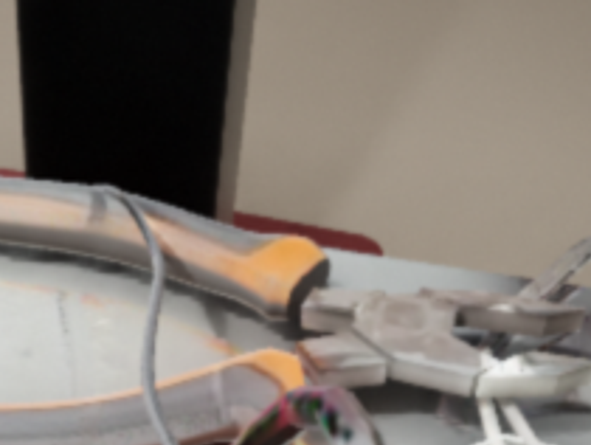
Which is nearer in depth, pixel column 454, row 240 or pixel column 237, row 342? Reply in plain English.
Pixel column 237, row 342, I think.
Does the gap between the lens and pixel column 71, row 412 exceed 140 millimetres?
Yes
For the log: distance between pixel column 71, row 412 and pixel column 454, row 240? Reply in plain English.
About 1167 millimetres.
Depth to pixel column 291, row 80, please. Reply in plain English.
Around 1630 millimetres.
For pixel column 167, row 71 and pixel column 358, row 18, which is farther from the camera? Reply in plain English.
I think pixel column 358, row 18.
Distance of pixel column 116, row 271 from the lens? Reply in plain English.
336 millimetres, roughly.
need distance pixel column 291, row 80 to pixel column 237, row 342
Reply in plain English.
Around 1329 millimetres, point to point.
